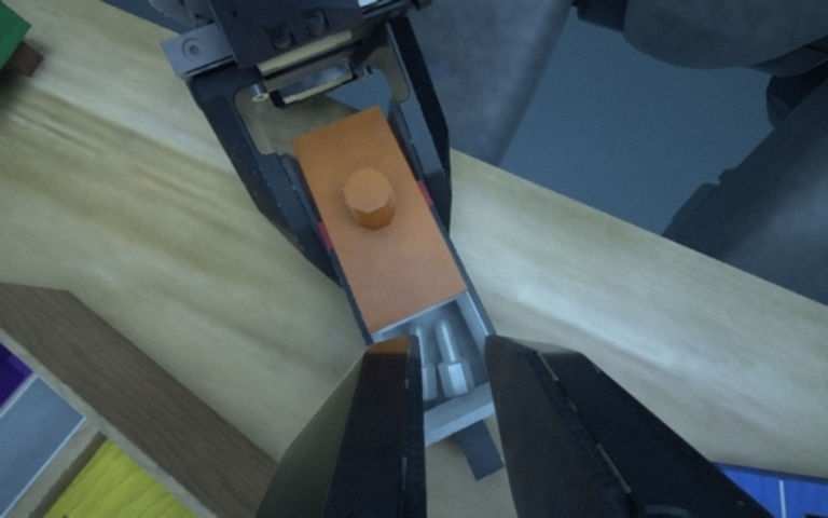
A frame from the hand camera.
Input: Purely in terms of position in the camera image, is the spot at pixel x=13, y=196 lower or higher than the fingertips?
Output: Higher
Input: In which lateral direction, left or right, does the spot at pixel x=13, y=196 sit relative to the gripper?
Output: Left
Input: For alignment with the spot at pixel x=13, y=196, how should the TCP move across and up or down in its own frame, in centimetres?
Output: Left 18.4cm, then up 2.8cm
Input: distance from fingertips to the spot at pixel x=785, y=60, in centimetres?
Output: Roughly 24.9cm
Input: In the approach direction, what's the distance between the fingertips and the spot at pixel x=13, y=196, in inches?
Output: Roughly 3.1in
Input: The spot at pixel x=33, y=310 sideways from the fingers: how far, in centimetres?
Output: Left 13.7cm
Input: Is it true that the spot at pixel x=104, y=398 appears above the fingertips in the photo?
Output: No
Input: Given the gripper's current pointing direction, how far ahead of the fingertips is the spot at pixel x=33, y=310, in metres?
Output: Roughly 0.032m
